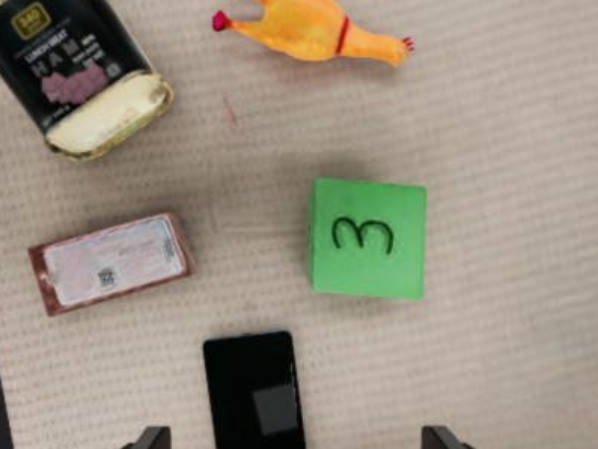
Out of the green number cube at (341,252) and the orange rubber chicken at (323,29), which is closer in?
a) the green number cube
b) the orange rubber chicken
a
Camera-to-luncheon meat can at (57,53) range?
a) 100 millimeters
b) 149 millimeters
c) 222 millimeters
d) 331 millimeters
c
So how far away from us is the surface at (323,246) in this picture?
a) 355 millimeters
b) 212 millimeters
b
